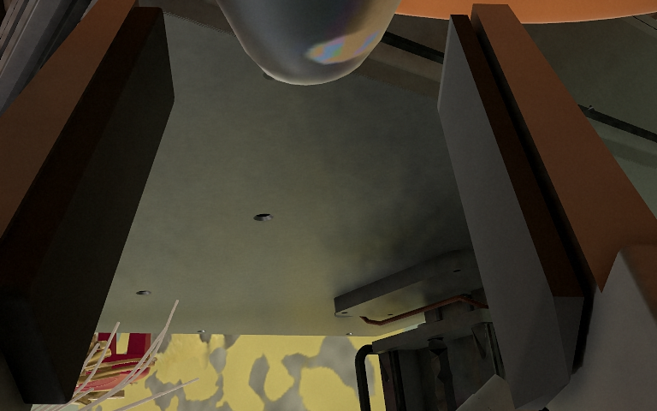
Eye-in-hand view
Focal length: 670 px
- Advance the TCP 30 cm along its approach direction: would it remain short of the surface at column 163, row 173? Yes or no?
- no
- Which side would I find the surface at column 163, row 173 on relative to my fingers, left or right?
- left
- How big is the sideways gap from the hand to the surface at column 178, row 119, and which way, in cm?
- 6.2 cm to the left
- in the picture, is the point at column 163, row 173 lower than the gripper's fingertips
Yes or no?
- yes
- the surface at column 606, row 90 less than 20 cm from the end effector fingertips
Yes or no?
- no
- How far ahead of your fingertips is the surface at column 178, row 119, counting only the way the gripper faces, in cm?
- 17.8 cm
